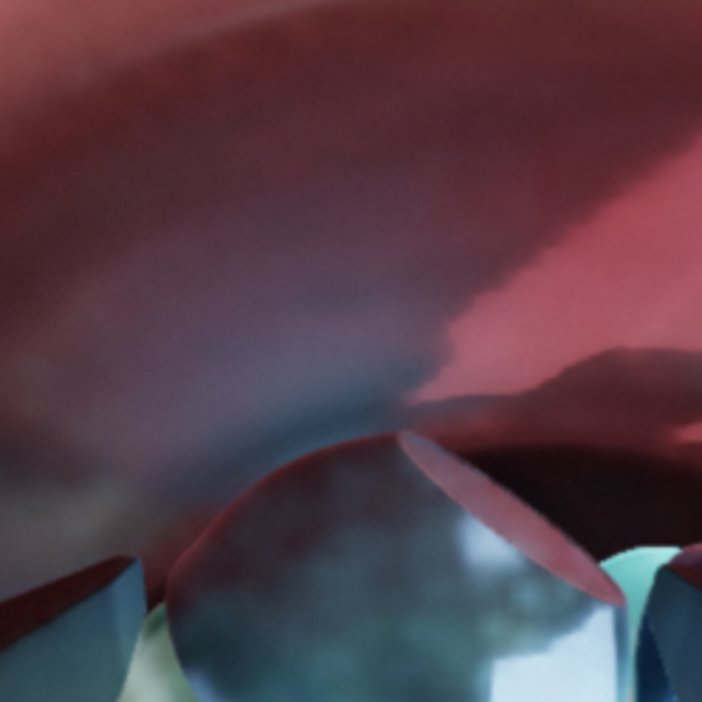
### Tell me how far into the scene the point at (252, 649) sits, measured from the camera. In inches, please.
3.7 inches

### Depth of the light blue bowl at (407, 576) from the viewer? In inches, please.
3.7 inches

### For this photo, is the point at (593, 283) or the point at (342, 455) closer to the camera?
The point at (593, 283)

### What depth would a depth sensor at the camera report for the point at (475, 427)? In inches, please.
6.2 inches

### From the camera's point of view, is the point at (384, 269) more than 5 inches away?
No

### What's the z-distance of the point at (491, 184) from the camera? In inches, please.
2.4 inches

